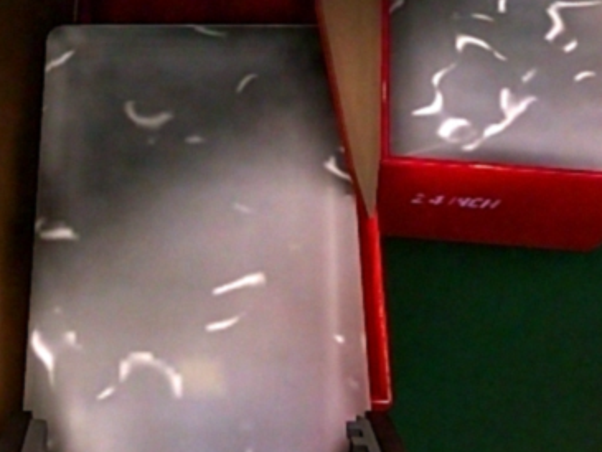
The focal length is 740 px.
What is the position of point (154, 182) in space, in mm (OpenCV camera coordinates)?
(-27, -8, 132)

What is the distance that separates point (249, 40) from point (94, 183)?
4.2 cm

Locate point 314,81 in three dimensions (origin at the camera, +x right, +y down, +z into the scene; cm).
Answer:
(0.1, -2.7, 14.6)

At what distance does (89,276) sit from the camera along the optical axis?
123 millimetres

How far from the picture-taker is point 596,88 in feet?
0.634

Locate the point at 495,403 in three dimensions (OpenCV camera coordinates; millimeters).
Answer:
(49, 47, 203)

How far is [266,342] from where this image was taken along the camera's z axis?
124 millimetres

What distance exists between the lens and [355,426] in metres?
0.121

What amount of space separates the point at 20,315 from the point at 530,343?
137 millimetres

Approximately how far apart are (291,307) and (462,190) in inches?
2.93

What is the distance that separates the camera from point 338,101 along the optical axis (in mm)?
119

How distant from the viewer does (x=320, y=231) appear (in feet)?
0.439

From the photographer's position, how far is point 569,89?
0.192 meters

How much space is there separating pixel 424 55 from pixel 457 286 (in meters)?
0.063

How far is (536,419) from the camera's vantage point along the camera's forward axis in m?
0.203

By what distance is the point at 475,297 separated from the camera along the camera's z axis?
21.3 centimetres
